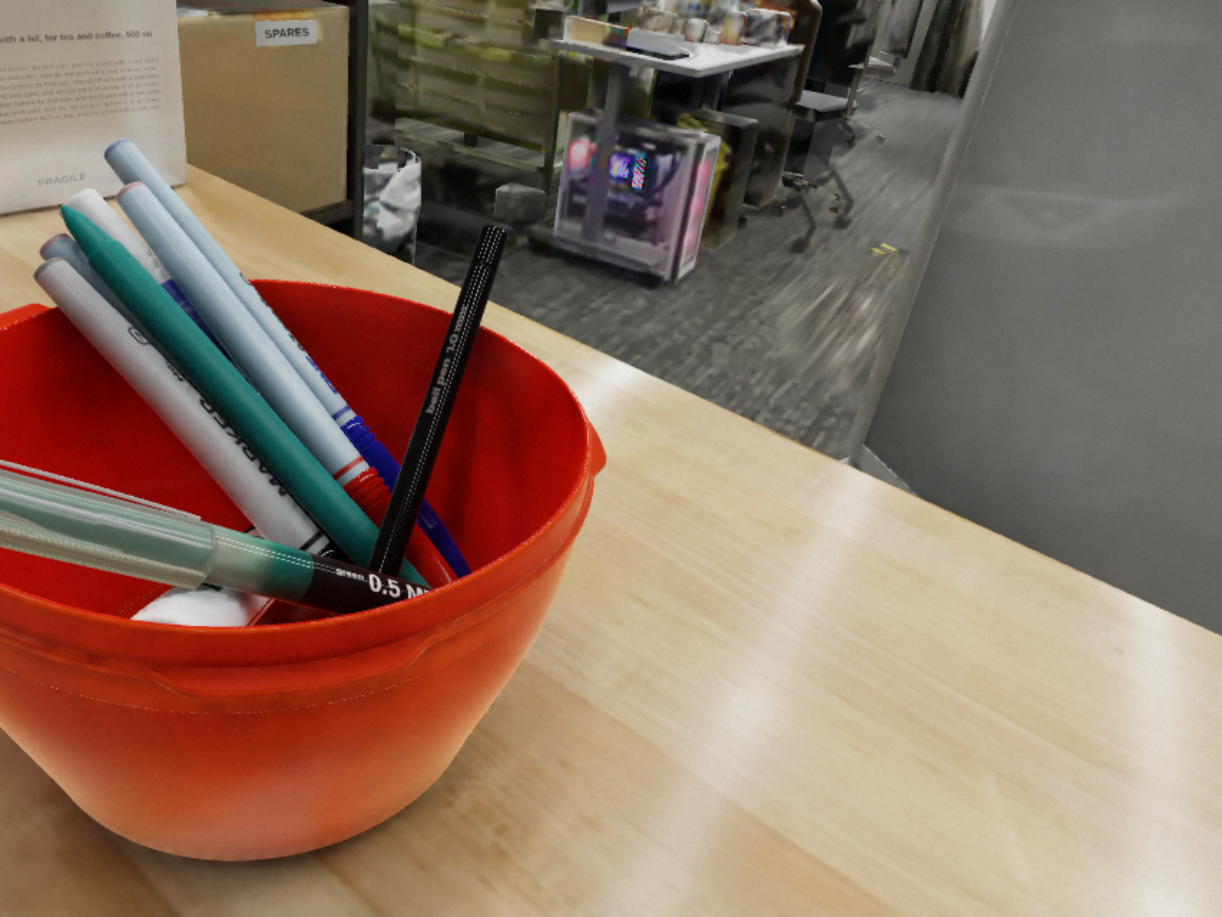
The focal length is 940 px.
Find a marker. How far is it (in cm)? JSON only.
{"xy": [272, 363], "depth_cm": 22.6}
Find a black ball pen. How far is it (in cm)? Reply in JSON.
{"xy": [437, 404], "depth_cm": 22.6}
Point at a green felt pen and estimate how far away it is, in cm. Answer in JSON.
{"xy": [118, 270], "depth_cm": 21.3}
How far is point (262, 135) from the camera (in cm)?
119.6
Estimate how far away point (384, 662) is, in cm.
14.7
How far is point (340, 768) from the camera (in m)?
0.17
